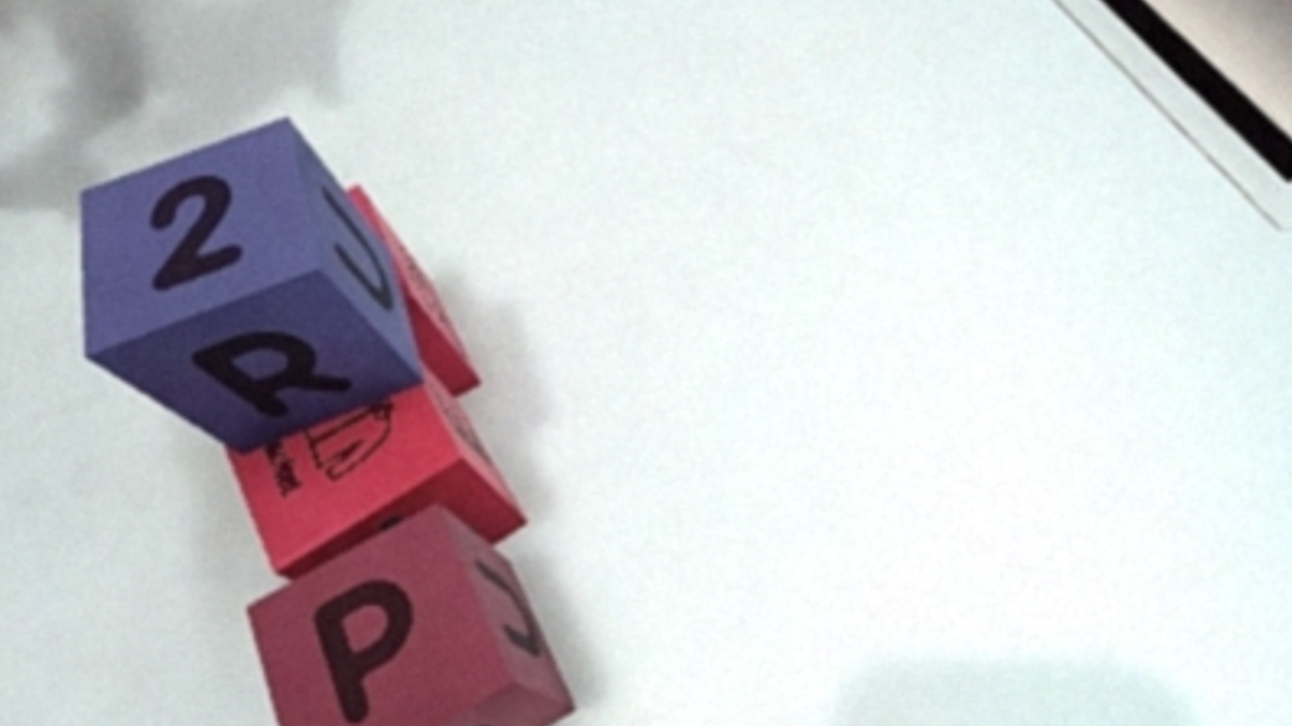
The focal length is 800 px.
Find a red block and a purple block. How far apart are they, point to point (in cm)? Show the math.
Red block: at (375, 642), depth ≈ 18.0 cm
Purple block: at (209, 265), depth ≈ 16.8 cm
Gap in the image plane ≈ 8.8 cm
Depth gap = 18.0 − 16.8 = 1.2 cm
Total distance = √(gap in the image plane² + depth gap²) = √(8.8² + 1.2²) = 8.9 cm
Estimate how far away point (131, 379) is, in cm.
17.0
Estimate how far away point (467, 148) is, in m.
0.32
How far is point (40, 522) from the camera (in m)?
0.26
